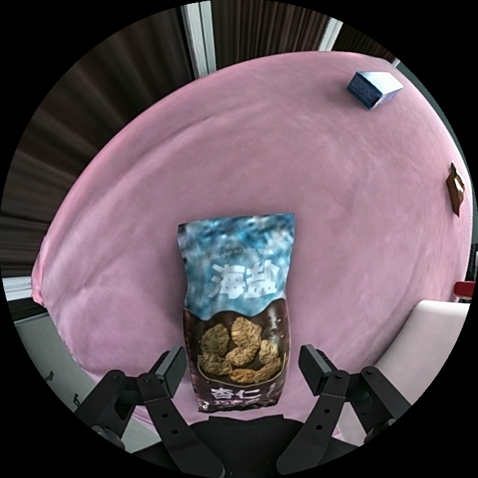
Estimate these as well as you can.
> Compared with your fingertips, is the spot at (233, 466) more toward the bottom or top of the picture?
bottom
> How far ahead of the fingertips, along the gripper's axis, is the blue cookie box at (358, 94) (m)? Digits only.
0.016
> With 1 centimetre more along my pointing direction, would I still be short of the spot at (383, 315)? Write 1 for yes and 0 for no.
1
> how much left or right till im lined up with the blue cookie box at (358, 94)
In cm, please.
18.6 to the right
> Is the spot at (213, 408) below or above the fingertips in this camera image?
below
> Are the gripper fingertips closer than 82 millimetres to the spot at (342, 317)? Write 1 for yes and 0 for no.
0
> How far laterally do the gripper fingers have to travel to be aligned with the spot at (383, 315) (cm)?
17.0 to the right
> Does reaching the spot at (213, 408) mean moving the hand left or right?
left
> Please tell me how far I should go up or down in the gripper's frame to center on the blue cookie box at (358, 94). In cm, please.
31.7 up
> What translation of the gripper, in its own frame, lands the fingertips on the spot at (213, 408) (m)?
0.031 to the left / 0.093 down / 0.011 forward
